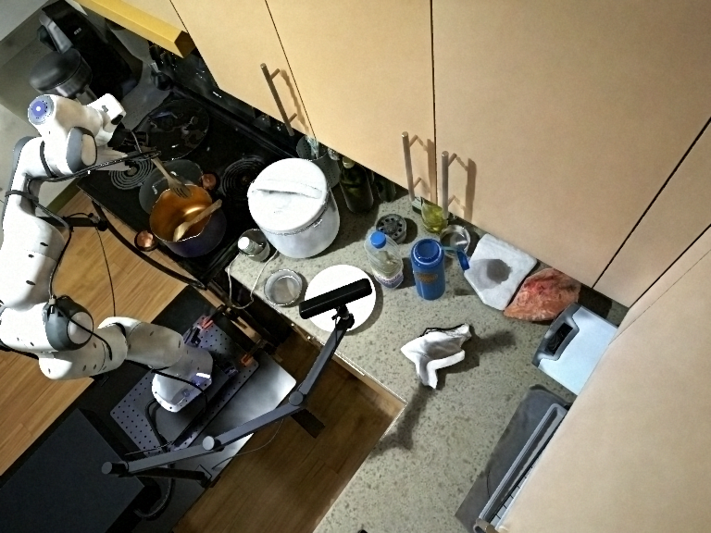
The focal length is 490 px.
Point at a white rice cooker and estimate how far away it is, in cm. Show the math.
Location: (304, 204)
Opposite edges: (272, 163), (317, 253)
Apparent size = √((317 − 272)² + (253 − 163)²) = 101 px
Physical size ≈ 32.6 cm
Depth = focal length × physical size / apparent size = 490 × 32.6 / 101 = 158.2 cm
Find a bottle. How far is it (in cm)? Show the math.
Location: (349, 182)
Opposite edges: (343, 192), (369, 184)
Apparent size = √((369 − 343)² + (192 − 184)²) = 27 px
Physical size ≈ 9.0 cm
Depth = focal length × physical size / apparent size = 490 × 9.0 / 27 = 163.3 cm
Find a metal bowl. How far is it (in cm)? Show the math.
Location: (286, 285)
Opposite edges: (264, 287), (301, 287)
Apparent size = 301 − 264 = 37 px
Physical size ≈ 12.6 cm
Depth = focal length × physical size / apparent size = 490 × 12.6 / 37 = 166.9 cm
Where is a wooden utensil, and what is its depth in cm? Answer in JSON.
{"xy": [174, 183], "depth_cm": 156.3}
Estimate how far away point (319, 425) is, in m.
2.213
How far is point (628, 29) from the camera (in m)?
0.482
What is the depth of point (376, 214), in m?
1.736
